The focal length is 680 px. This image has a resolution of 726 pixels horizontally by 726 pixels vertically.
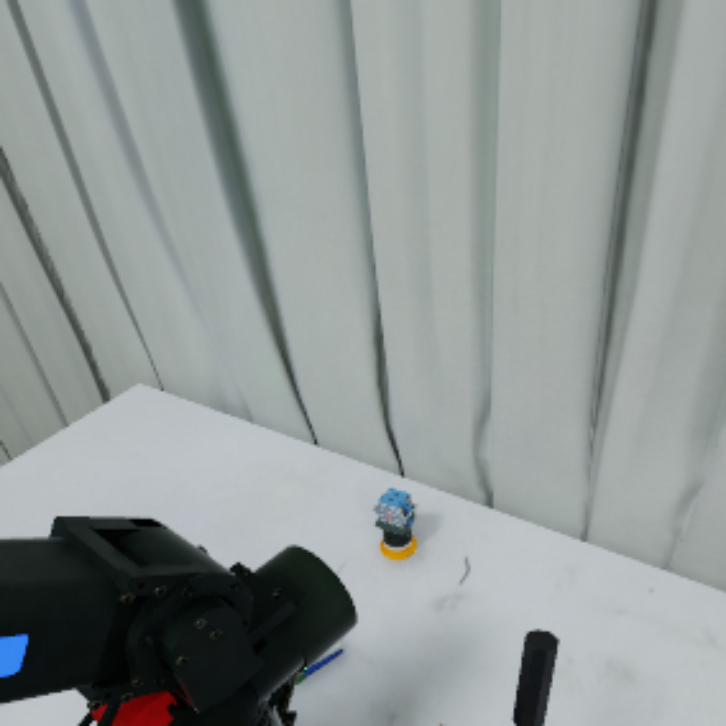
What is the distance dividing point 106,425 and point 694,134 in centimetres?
79.6

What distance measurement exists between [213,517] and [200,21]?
0.494 metres

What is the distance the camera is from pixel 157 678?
293mm

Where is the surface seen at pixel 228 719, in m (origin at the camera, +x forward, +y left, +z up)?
(0.331, 0.069, -0.185)

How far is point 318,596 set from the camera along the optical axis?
36.6 centimetres

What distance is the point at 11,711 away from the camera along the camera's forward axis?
1.977ft

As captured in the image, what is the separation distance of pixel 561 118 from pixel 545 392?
0.789 feet

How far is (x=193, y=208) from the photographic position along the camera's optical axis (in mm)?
854

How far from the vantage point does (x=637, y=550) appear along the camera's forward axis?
68.4cm

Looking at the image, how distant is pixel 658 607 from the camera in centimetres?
61.7

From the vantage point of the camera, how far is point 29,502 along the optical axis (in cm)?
86.0

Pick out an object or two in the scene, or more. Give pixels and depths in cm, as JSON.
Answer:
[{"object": "lever", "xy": [548, 642], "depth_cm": 32.3}]

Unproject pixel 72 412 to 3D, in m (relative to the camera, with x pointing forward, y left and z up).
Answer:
(1.284, 0.488, -0.113)

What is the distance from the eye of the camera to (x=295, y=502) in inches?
32.05

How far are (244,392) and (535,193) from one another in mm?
511
